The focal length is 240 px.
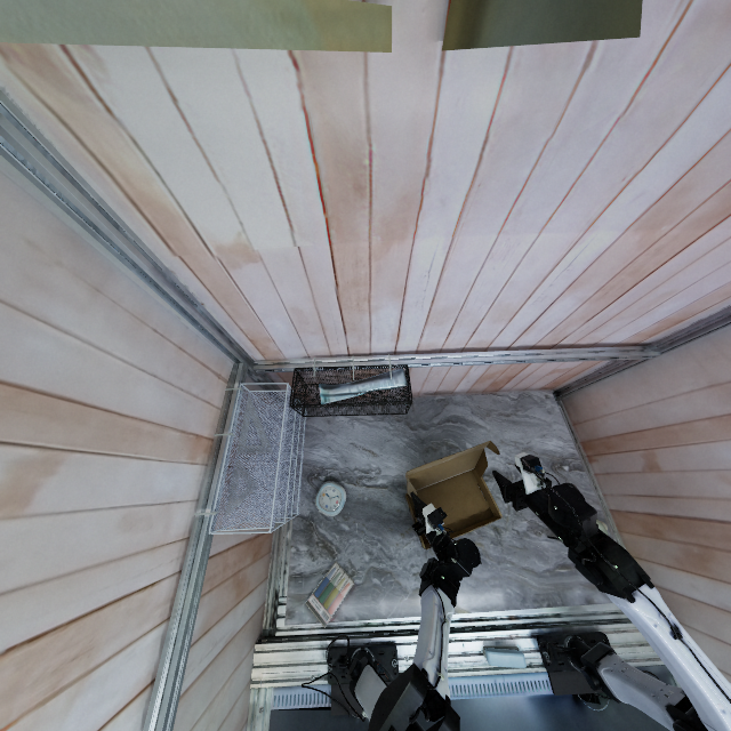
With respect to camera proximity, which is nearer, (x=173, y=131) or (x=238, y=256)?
(x=173, y=131)

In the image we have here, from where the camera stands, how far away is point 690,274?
0.475 metres

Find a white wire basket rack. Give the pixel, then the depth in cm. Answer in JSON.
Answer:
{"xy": [273, 508], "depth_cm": 48.5}

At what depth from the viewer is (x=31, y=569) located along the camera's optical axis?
0.836ft

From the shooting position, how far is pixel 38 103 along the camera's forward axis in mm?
225

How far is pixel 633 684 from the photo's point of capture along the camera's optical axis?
0.486m

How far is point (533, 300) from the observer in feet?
1.765

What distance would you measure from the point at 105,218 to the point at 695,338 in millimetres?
1236

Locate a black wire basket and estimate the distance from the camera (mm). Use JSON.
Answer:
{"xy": [409, 391], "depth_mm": 666}

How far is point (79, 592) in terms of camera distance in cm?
29.5

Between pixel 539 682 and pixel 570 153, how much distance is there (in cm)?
122.5

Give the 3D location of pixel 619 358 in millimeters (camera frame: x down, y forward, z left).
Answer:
(-22, 694, -747)

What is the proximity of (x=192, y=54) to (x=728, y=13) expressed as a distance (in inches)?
19.17

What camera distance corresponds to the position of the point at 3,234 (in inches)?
9.38

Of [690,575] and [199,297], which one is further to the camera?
[690,575]

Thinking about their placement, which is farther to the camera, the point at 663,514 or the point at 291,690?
the point at 663,514

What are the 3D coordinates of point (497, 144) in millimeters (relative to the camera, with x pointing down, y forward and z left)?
(-266, 284, -159)

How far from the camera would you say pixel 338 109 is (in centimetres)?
24.9

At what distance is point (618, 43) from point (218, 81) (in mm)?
384
